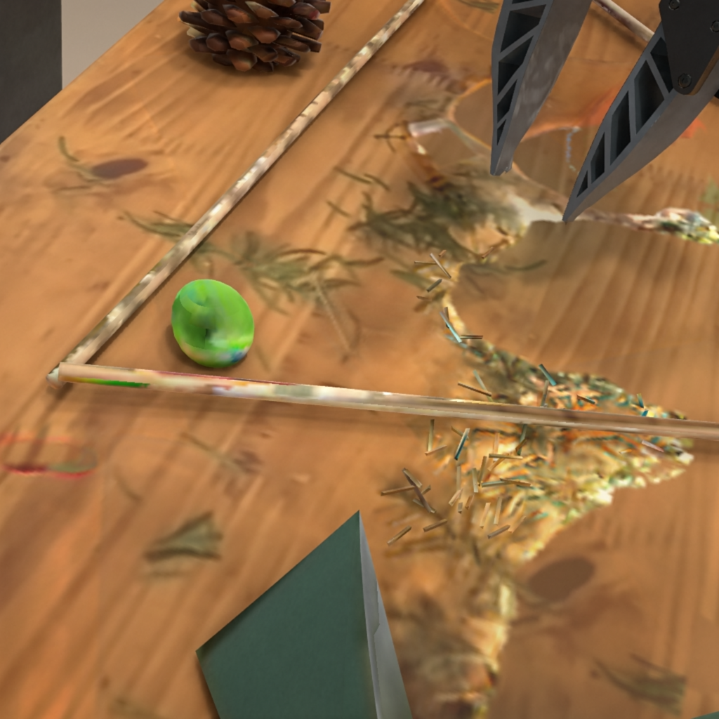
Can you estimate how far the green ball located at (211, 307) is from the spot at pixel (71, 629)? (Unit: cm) 11.0 cm
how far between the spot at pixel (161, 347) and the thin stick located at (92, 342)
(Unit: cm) 2.5 cm
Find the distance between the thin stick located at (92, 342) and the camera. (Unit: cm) 38.2 cm
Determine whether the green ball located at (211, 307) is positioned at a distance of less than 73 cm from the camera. Yep
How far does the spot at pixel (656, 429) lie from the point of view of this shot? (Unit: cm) 38.6 cm
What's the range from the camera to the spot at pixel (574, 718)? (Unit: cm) 31.7 cm
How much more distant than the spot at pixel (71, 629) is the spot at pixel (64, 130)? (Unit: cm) 16.5 cm
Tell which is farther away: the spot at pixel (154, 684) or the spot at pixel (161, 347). The spot at pixel (161, 347)
